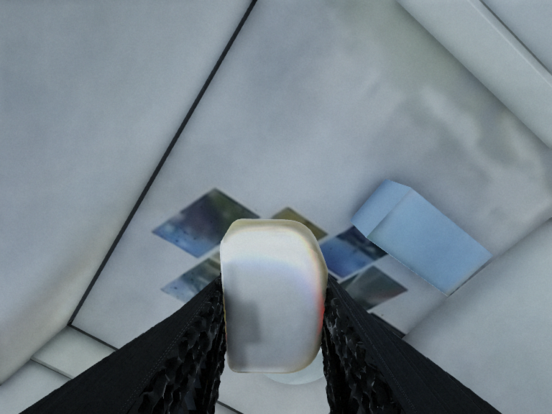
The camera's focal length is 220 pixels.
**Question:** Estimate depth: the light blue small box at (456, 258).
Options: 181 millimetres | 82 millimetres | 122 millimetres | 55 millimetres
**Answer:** 122 millimetres

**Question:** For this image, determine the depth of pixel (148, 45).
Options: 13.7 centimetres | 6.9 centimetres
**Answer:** 6.9 centimetres

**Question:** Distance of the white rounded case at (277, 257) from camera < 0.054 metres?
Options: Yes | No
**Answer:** No

